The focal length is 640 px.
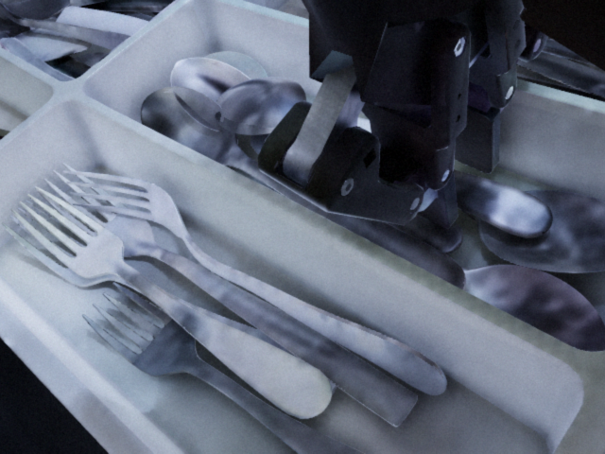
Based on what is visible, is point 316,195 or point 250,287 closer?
point 316,195

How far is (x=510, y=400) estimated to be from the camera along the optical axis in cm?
20.1

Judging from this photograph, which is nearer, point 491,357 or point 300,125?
point 300,125

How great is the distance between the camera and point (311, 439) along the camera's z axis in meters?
0.212

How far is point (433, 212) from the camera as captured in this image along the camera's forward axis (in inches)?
9.86

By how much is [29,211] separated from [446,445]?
0.216 metres

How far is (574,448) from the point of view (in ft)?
0.511

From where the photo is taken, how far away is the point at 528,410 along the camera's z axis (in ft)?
0.648

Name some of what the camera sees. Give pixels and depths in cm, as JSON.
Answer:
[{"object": "fork", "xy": [62, 271], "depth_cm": 29.2}, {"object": "spoon", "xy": [530, 217], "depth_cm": 24.2}]

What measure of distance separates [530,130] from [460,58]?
0.091m

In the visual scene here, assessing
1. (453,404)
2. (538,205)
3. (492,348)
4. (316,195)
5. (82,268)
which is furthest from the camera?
(82,268)

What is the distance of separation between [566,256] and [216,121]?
0.177m

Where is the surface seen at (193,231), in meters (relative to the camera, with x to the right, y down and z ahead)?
(-0.050, 0.002, 0.293)

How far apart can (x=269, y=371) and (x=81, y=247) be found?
119 millimetres

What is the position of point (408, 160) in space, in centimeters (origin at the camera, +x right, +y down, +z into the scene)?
(3.5, -2.2, 21.2)

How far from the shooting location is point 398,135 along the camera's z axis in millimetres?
207

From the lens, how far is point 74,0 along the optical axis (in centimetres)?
40.8

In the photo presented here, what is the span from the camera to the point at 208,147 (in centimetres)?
32.2
